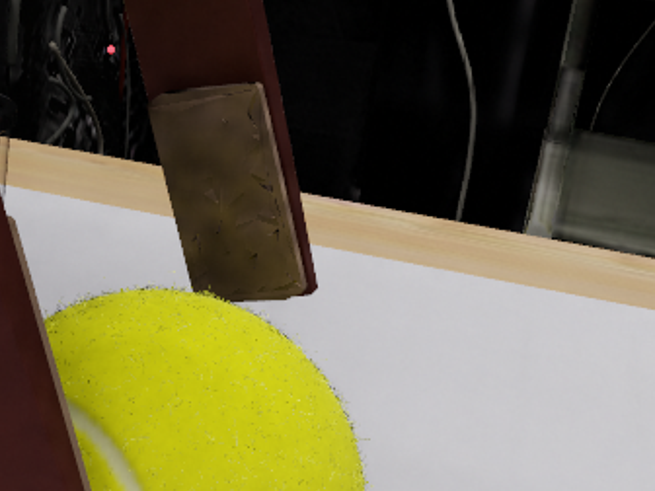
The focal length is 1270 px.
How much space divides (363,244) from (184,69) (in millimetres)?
233

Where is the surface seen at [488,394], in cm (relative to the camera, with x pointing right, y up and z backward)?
(4.0, -3.7, -31.6)

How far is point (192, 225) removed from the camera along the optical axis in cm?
23.2

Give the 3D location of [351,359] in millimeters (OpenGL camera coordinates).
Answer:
(6, -29, -324)

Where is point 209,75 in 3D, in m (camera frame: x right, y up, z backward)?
(-0.021, 0.030, -0.224)

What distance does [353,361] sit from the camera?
32.3cm

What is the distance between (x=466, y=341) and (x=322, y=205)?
0.15 m

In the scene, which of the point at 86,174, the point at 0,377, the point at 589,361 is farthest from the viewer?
the point at 86,174

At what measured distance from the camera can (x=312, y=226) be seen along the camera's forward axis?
1.516 ft

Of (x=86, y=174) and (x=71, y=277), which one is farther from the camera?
(x=86, y=174)

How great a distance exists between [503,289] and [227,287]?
0.16 metres

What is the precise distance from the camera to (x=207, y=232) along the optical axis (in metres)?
0.23

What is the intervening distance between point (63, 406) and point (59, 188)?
318 mm

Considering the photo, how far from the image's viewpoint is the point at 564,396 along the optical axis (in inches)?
12.64

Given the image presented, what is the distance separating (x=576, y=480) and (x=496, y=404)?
34mm

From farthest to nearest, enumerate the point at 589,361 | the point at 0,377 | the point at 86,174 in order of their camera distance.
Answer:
1. the point at 86,174
2. the point at 589,361
3. the point at 0,377

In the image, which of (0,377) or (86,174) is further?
(86,174)

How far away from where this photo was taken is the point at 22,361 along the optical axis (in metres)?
0.15

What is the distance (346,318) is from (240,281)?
0.382 feet

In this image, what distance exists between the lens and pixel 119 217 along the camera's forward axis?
1.283 ft

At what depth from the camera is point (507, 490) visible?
27.6 cm

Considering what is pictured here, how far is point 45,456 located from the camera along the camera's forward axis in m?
0.15
